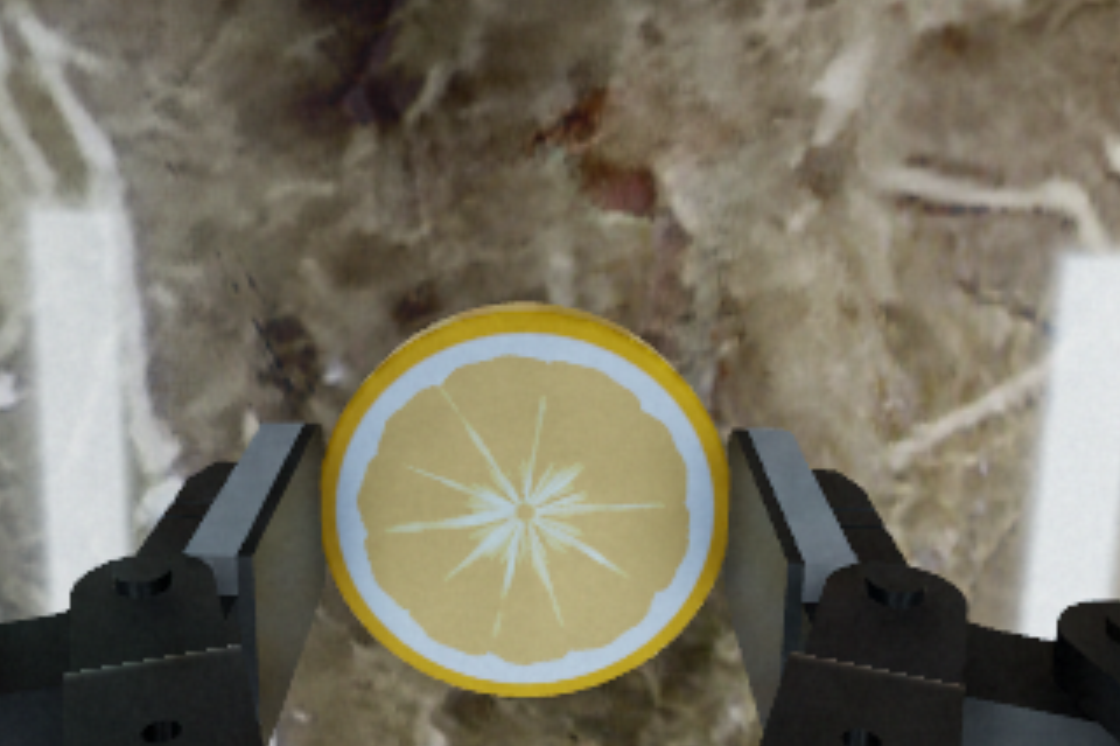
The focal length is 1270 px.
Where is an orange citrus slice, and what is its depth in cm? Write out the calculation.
Pixel: (607, 481)
Endpoints: (322, 499), (727, 499)
Span in pixels = 727 - 322 = 405 px
Actual span ≈ 4.9 cm
Distance = focal length × actual span / span in pixels = 1270 × 4.9 / 405 = 15.4 cm
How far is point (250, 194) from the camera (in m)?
0.193
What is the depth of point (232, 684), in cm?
8.6
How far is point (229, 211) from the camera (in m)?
0.194
